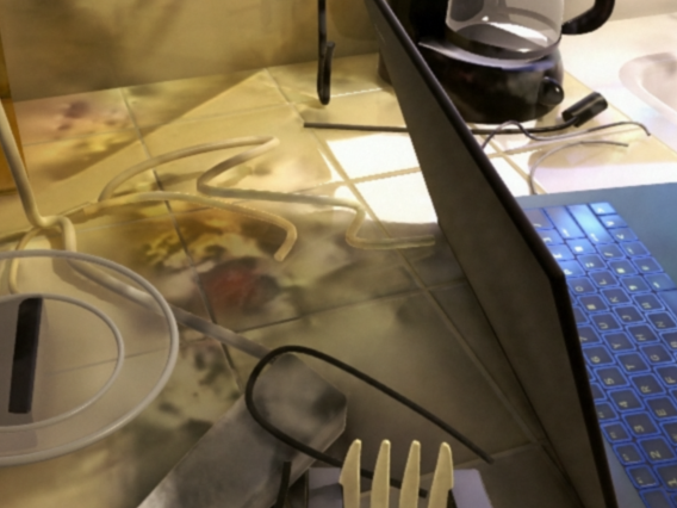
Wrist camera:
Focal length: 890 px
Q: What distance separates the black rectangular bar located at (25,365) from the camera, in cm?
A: 53.3 centimetres.
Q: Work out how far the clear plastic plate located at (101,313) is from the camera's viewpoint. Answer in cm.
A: 57.5 centimetres.
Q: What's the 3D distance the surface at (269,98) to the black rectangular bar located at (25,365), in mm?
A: 435 millimetres.
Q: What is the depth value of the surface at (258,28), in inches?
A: 36.0 inches.
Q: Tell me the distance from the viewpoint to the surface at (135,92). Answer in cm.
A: 89.0 centimetres.
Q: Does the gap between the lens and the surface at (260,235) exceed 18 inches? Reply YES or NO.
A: YES.
